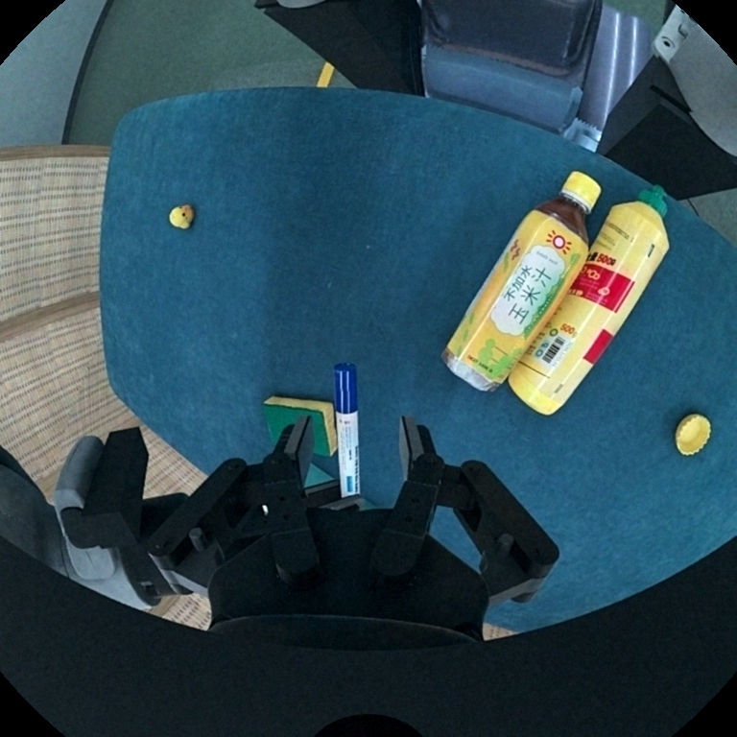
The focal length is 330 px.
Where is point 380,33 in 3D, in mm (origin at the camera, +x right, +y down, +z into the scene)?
(17, -477, 293)

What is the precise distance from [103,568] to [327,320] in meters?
0.320

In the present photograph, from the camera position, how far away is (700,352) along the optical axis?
215 millimetres

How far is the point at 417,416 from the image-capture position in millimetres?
366

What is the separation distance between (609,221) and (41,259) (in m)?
1.264

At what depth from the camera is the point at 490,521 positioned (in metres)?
0.103

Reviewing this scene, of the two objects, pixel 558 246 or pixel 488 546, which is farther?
pixel 558 246

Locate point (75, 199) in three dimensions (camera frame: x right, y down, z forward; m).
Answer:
(-0.892, -0.515, 0.619)

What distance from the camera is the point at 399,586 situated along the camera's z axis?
75mm

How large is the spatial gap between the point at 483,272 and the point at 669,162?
0.329 metres

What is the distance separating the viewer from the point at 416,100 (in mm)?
247

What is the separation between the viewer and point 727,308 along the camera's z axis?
0.186 meters

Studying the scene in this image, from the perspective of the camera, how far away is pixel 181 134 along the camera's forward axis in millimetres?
356

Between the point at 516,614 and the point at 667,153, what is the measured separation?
73.2 cm

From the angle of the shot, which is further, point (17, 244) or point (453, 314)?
point (17, 244)

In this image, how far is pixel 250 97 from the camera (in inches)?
11.86

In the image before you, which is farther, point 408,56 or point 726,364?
point 408,56

